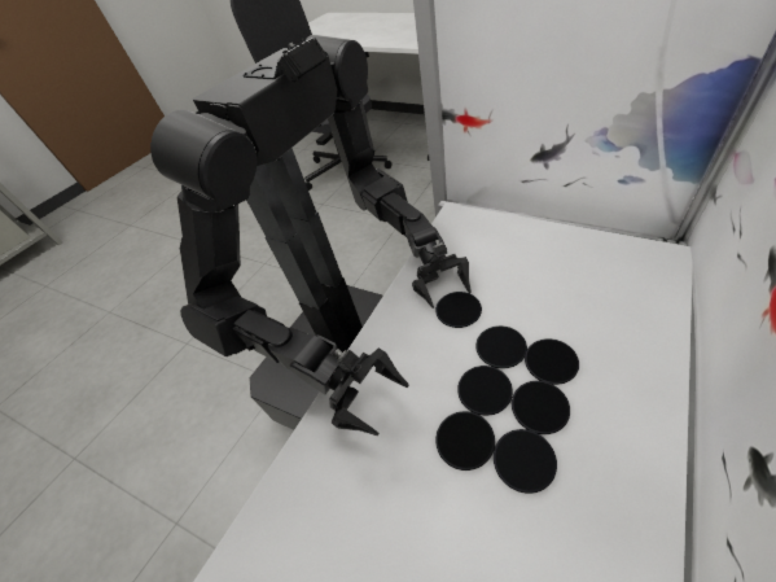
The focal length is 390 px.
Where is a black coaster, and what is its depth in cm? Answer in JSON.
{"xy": [450, 303], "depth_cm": 95.9}
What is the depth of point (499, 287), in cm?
98.6
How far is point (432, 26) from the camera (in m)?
0.940
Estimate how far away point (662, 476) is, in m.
0.667
